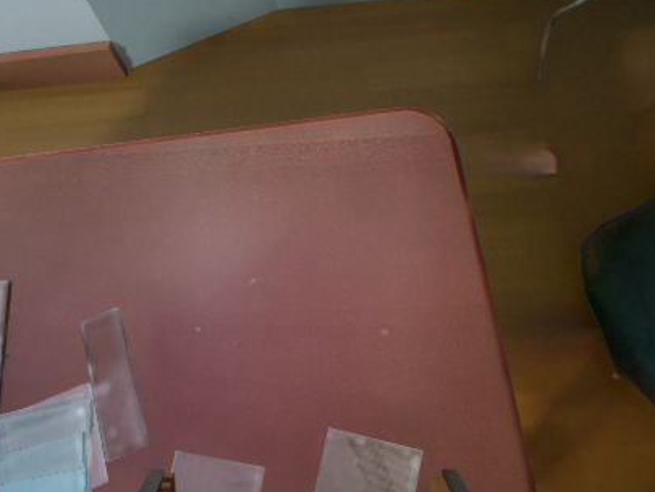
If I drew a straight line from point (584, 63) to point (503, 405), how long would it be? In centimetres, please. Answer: approx. 88.4 centimetres
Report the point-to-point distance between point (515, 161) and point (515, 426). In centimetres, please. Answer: approx. 70.9 centimetres
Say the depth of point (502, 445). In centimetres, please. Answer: approx. 26.6 centimetres
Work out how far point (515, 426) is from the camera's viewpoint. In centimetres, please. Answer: approx. 26.9 centimetres
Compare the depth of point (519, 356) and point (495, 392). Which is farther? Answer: point (519, 356)
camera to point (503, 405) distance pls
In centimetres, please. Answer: approx. 27.2 centimetres
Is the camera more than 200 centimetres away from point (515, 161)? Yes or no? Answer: no
